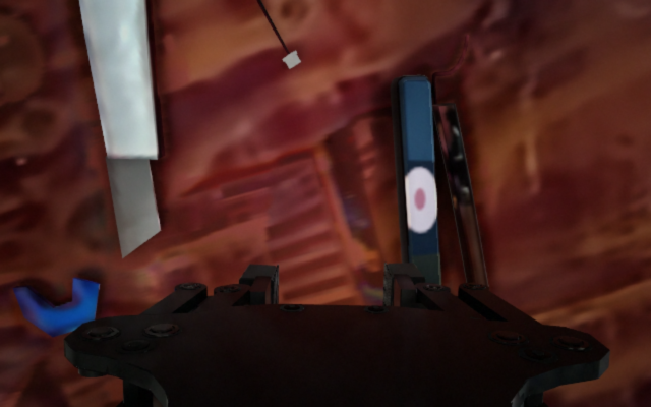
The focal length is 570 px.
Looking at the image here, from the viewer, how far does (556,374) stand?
0.086 metres

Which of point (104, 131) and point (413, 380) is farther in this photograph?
point (104, 131)

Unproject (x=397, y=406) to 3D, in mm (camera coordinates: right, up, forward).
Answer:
(9, -26, 73)

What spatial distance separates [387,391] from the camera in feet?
0.252

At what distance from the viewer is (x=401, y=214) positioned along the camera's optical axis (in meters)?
0.207

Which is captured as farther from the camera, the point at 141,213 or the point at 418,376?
the point at 141,213

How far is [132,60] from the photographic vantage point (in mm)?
197

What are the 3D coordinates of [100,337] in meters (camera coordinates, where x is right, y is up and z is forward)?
(-0.037, -0.022, 0.093)

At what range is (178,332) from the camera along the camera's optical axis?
0.316 ft

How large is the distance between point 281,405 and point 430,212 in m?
0.139

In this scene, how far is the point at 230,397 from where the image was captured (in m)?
0.074

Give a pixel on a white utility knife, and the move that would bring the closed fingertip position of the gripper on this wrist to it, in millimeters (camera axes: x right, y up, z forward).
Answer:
[122, 121], offset (-74, 54, 33)

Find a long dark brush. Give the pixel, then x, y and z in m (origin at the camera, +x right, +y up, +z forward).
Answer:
(455, 154), at (0.045, 0.017, 0.199)

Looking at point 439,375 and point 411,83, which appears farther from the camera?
point 411,83

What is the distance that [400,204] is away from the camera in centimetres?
20.7

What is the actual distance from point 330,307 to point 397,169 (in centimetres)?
10.2

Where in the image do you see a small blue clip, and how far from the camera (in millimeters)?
(40,306), 218 millimeters

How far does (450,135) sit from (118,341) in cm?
13.8

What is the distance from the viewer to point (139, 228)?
8.28 inches
